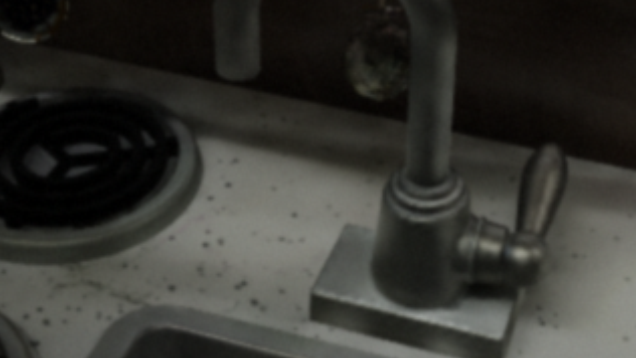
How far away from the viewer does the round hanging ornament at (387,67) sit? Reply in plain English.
Judging by eye, the round hanging ornament at (387,67) is 0.630 meters from the camera.
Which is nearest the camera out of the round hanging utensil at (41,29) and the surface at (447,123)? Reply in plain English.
Looking at the round hanging utensil at (41,29) and the surface at (447,123), what sits nearer the lens is the surface at (447,123).
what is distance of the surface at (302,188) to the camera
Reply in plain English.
The camera depth at the surface at (302,188) is 0.669 meters.
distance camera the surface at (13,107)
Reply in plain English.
The z-distance from the camera to the surface at (13,107) is 0.696 meters.
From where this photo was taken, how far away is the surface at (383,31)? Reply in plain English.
From the lens, the surface at (383,31) is about 0.623 meters away.
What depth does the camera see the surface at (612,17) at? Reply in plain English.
The surface at (612,17) has a depth from the camera of 0.631 meters.
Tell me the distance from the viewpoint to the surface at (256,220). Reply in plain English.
In this image, the depth of the surface at (256,220) is roughly 0.650 meters.
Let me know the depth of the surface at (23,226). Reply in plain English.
Relative to the camera, the surface at (23,226) sits at a depth of 0.640 meters.
